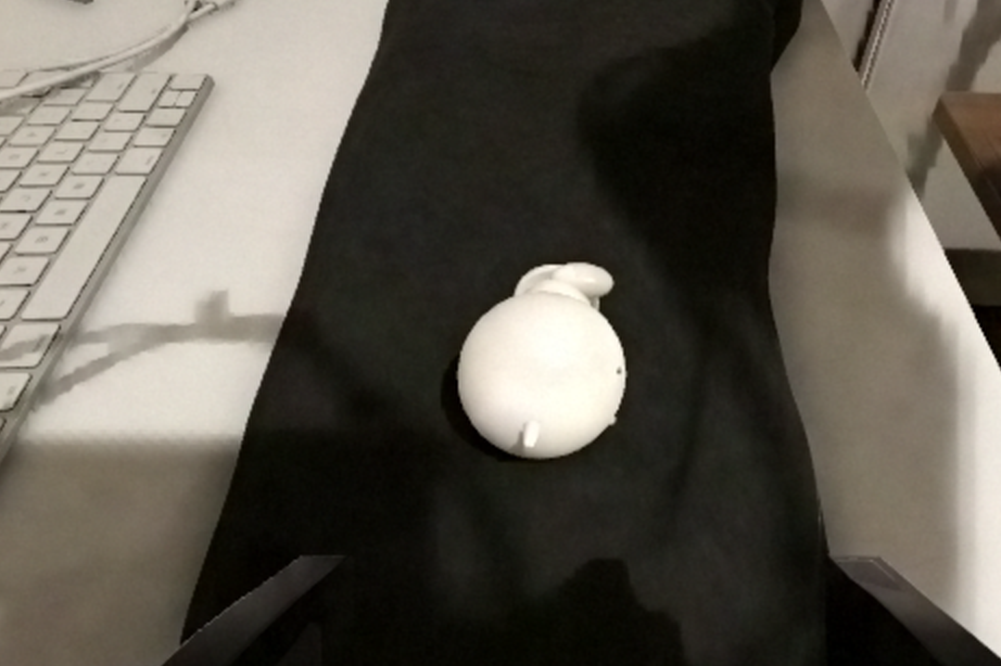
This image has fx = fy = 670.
Estimate the small white round figurine's real width, not how big it looks in the image. [mm]

44

Distance of the small white round figurine from the lens (mm)?

169

How far away does the white keyboard sit from the point where this was shot (mm)?

282

Length of the straight line joining the white keyboard at (16, 233) and the small white round figurine at (513, 372) (mm)?

254

